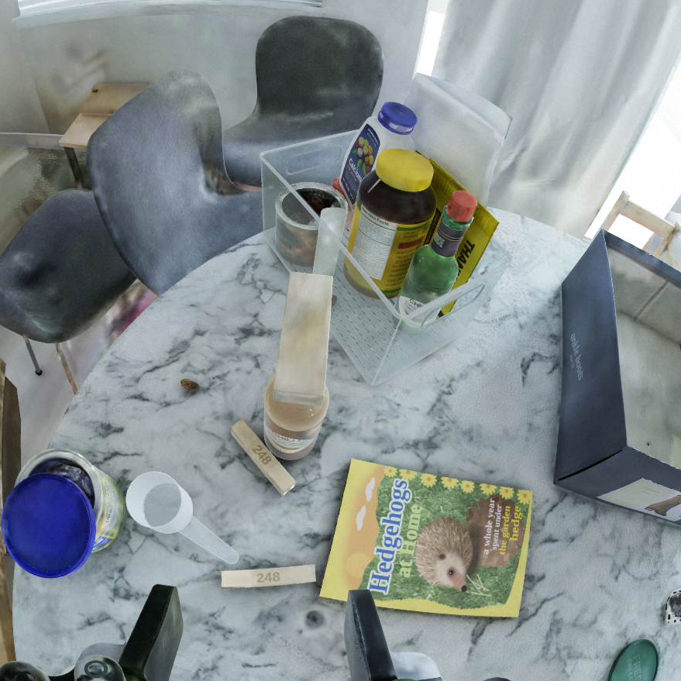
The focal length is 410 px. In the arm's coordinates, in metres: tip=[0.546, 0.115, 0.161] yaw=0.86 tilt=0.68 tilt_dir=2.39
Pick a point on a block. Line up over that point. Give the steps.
Block: pixel (304, 576)
Where the gripper would land: (266, 582)
Gap right in the picture ≈ 0.030 m
Gap up in the picture ≈ 0.005 m
Picture right, in the arm's axes = (cos(yaw), sin(yaw)) = (cos(0.86), sin(0.86)) = (0.652, 0.758)
Picture up, in the arm's axes = (-sin(yaw), cos(yaw)) = (-0.758, 0.652)
Move = gap right * picture right + gap up * picture up = 0.030 * (0.652, 0.758) + 0.005 * (-0.758, 0.652) = (0.016, 0.026) m
Goal = tip + move = (0.546, 0.115) + (0.016, 0.026) = (0.562, 0.141) m
Distance to move = sqrt(0.016^2 + 0.026^2) = 0.031 m
Lined up before moving (within 0.02 m)? 0.031 >= 0.02, so no
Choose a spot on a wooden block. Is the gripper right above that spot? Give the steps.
Wooden block: pixel (302, 292)
Where the gripper would land: (266, 582)
Gap right in the picture ≈ 0.019 m
Gap up in the picture ≈ 0.156 m
Picture right, in the arm's axes = (cos(yaw), sin(yaw)) = (cos(0.86), sin(0.86)) = (0.652, 0.758)
Picture up, in the arm's axes = (-sin(yaw), cos(yaw)) = (-0.758, 0.652)
Move = gap right * picture right + gap up * picture up = 0.019 * (0.652, 0.758) + 0.156 * (-0.758, 0.652) = (-0.106, 0.116) m
Goal = tip + move = (0.546, 0.115) + (-0.106, 0.116) = (0.440, 0.231) m
Distance to move = sqrt((-0.106)^2 + 0.116^2) = 0.157 m
Lined up (within 0.02 m)? 0.157 >= 0.02, so no
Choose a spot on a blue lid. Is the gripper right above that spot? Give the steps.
Blue lid: pixel (42, 527)
Where the gripper would land: (266, 582)
Gap right in the picture ≈ -0.177 m
Gap up in the picture ≈ 0.023 m
Picture right, in the arm's axes = (cos(yaw), sin(yaw)) = (cos(0.86), sin(0.86)) = (0.652, 0.758)
Picture up, in the arm's axes = (-sin(yaw), cos(yaw)) = (-0.758, 0.652)
Move = gap right * picture right + gap up * picture up = -0.177 * (0.652, 0.758) + 0.023 * (-0.758, 0.652) = (-0.133, -0.119) m
Goal = tip + move = (0.546, 0.115) + (-0.133, -0.119) = (0.413, -0.004) m
Distance to move = sqrt((-0.133)^2 + (-0.119)^2) = 0.178 m
Lined up (within 0.02 m)? 0.178 >= 0.02, so no
